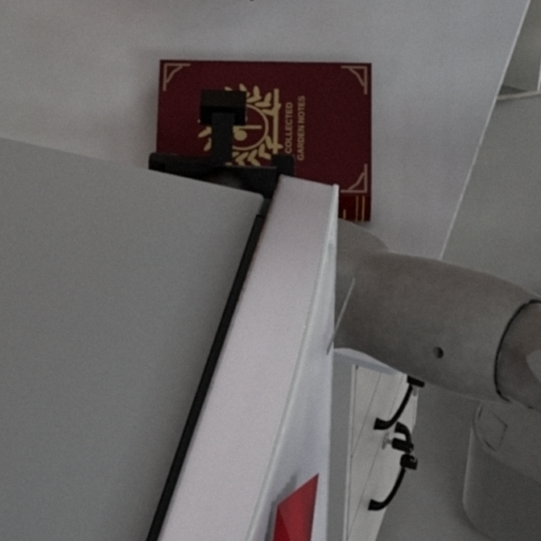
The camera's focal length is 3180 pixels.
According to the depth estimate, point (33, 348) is 2.2 m from the camera.
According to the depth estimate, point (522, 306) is 2.7 m from the camera.
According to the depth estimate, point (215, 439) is 2.1 m from the camera.
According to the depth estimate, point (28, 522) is 2.1 m from the camera.
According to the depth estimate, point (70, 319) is 2.2 m from the camera.
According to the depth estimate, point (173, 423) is 2.1 m from the camera.
